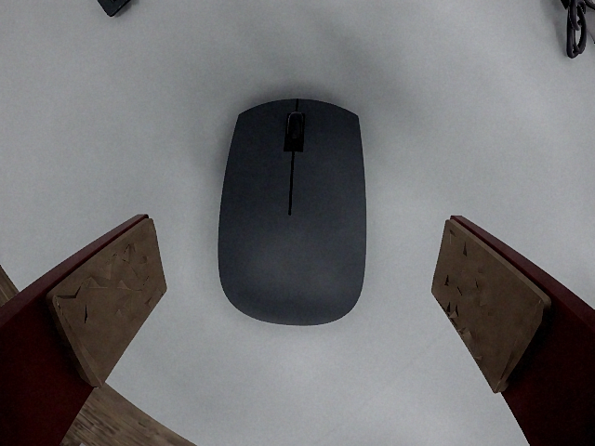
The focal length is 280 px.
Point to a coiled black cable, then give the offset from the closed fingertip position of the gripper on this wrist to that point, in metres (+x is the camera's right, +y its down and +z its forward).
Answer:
(570, 53), offset (0.223, -0.148, 0.054)

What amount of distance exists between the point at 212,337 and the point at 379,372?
10.2 cm

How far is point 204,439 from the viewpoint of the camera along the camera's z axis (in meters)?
0.155

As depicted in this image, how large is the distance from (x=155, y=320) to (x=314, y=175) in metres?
0.118

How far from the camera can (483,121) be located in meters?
0.137

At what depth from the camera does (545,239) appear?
0.151 m

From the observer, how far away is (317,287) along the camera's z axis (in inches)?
4.34

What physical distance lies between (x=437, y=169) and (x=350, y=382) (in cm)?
13.4

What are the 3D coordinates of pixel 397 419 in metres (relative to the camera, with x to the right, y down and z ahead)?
(0.071, 0.141, 0.161)

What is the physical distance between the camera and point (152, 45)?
0.398 feet

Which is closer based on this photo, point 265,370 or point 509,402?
point 509,402

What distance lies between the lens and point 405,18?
0.417 ft

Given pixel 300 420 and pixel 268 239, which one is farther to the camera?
pixel 300 420

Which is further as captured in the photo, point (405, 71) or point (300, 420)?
point (300, 420)

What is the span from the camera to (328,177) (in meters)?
0.109

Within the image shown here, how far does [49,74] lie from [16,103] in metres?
0.038

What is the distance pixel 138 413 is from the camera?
0.984 m

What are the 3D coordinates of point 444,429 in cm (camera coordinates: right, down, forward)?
(12.1, 16.9, 16.8)
